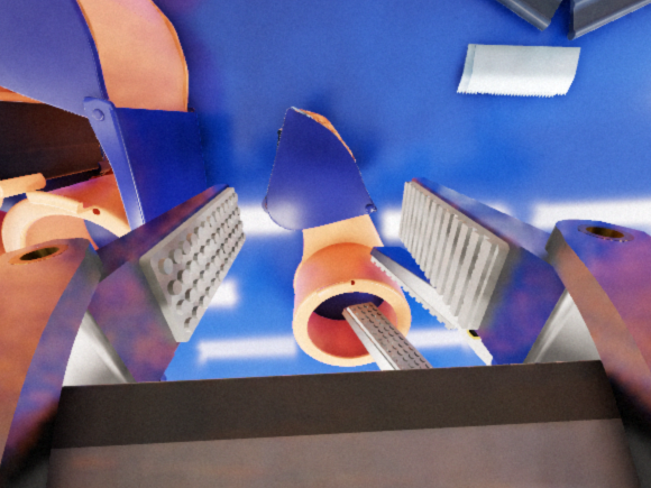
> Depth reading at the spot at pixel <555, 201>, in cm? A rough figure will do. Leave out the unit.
17
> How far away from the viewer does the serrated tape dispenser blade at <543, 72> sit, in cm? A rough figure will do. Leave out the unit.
14
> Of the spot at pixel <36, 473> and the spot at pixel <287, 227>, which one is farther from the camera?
spot at pixel <287, 227>
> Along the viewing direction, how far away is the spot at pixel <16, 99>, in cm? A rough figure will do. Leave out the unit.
12
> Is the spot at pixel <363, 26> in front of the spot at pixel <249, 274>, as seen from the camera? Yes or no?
Yes
